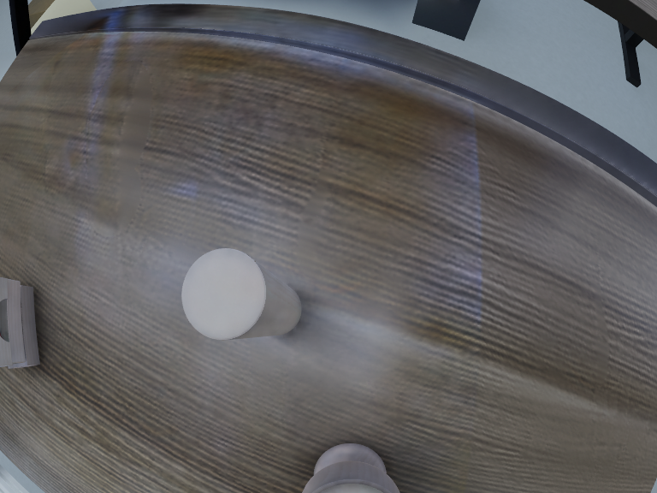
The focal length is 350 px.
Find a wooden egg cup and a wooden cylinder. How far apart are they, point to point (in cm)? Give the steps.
Wooden egg cup: pixel (352, 466), depth ≈ 14.6 cm
Wooden cylinder: pixel (223, 281), depth ≈ 10.7 cm
Offset across the image ≈ 9.1 cm
Depth offset = 14.6 − 10.7 = 3.9 cm
Total distance = √(offset across the image² + depth offset²) = √(9.1² + 3.9²) = 9.9 cm
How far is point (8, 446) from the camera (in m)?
0.180
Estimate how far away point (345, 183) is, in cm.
20.5
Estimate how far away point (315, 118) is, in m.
0.209
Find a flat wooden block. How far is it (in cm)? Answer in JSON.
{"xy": [25, 299], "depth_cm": 18.3}
